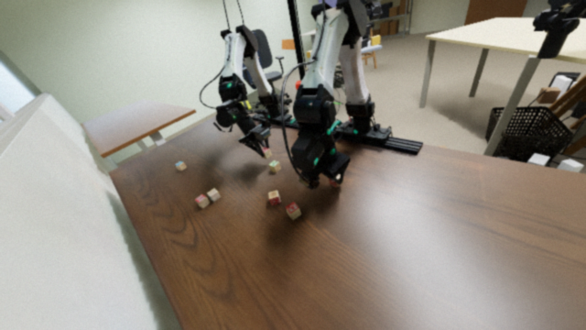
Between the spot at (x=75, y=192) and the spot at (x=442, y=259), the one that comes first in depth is the spot at (x=442, y=259).
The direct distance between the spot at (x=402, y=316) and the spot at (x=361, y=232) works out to 0.174 meters.
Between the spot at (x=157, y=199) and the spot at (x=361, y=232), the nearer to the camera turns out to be the spot at (x=361, y=232).
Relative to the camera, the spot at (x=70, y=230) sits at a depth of 0.490 meters.
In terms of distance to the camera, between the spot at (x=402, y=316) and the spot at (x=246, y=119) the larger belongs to the spot at (x=246, y=119).
